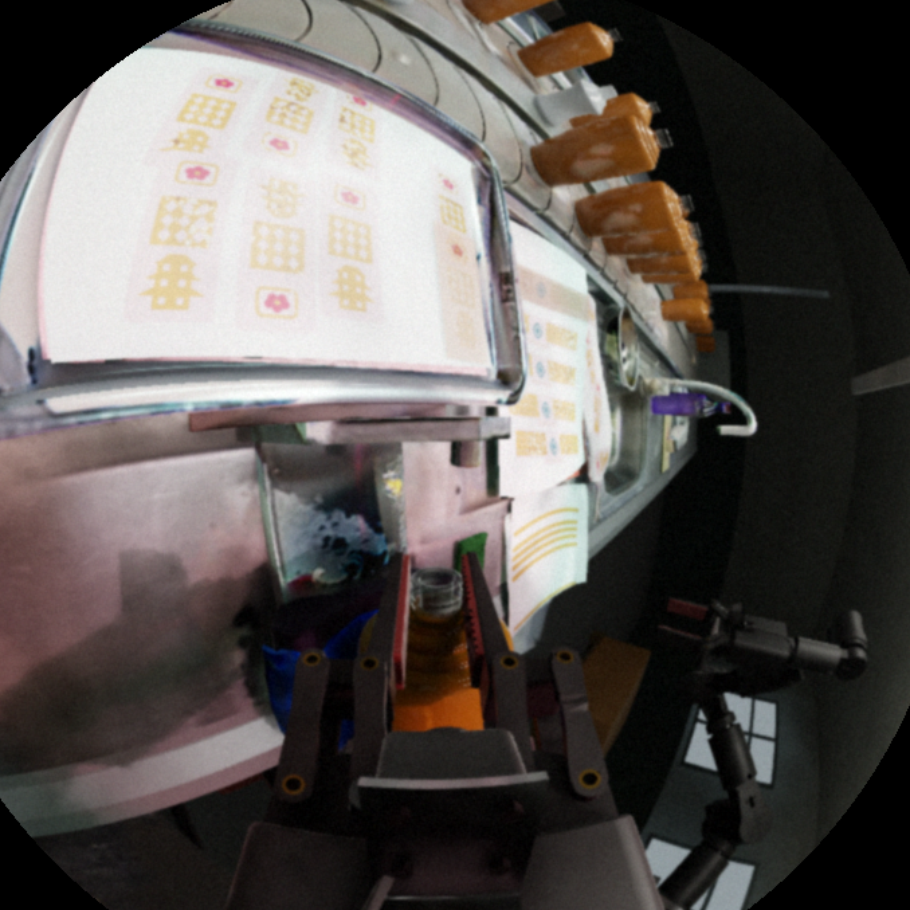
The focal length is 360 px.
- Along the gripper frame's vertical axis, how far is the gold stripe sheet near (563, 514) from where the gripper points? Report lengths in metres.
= 0.105 down
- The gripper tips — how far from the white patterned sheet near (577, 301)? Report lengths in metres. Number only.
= 0.427
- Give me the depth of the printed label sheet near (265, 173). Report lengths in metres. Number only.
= 0.121
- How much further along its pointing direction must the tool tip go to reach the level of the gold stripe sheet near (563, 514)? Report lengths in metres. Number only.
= 0.290
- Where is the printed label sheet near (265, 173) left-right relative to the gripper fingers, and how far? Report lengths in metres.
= 0.086 left
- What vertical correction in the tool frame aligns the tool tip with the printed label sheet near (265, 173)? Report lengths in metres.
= 0.213 up
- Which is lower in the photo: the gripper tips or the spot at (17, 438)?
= the gripper tips
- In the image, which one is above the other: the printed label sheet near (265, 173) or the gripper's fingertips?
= the printed label sheet near (265, 173)
